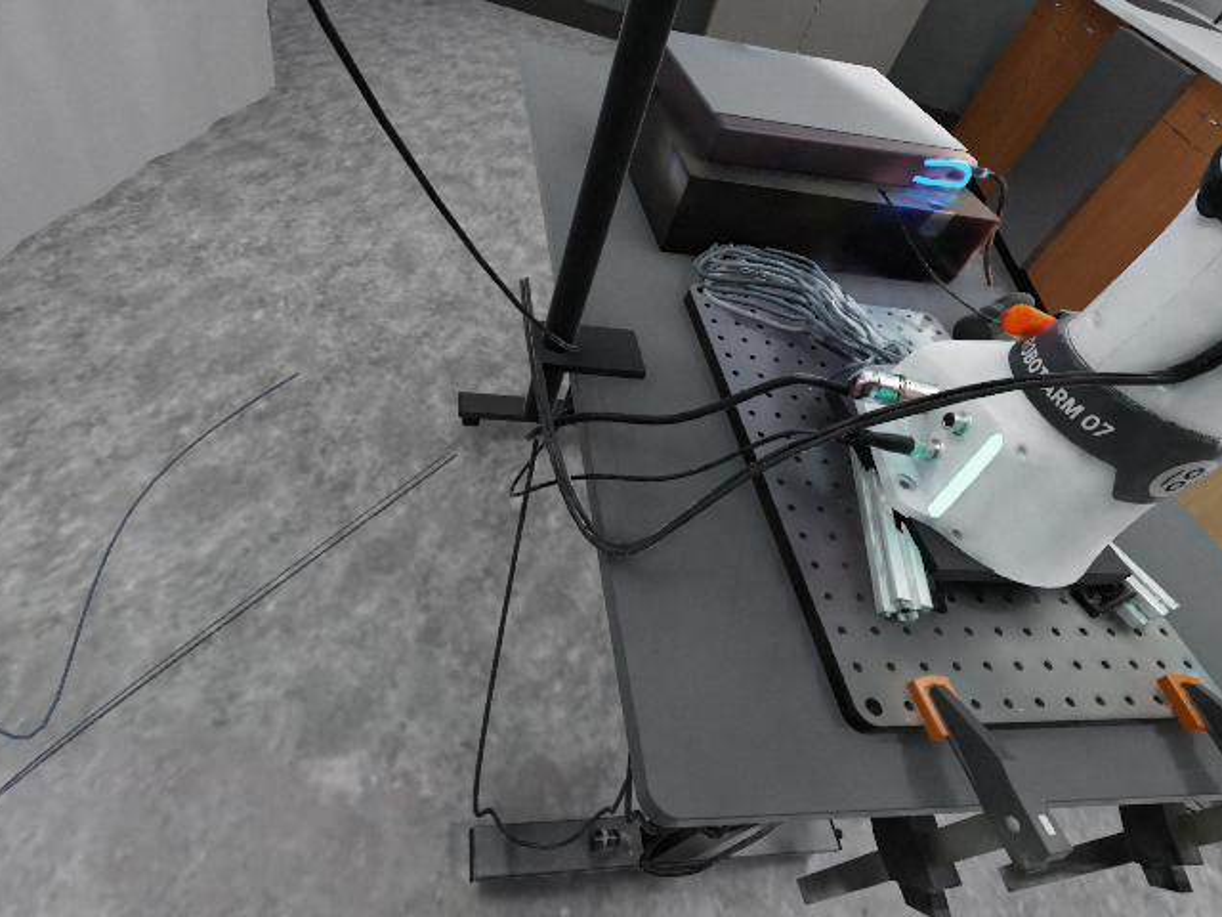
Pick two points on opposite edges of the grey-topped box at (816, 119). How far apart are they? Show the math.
Actual span ≈ 37.1 cm
Edges: (661, 90), (965, 147)
Apparent span = sqrt((965 - 661)^2 + (147 - 90)^2) = 309 px
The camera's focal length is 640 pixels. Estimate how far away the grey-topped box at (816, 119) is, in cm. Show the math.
Distance = focal length * actual span / apparent span = 640 * 37.1 / 309 = 76.8 cm
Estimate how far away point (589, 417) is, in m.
0.518
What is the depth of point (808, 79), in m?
0.816
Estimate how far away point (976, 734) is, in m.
0.376
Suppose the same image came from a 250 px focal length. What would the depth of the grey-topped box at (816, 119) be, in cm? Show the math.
Distance = focal length * actual span / apparent span = 250 * 37.1 / 309 = 30.0 cm
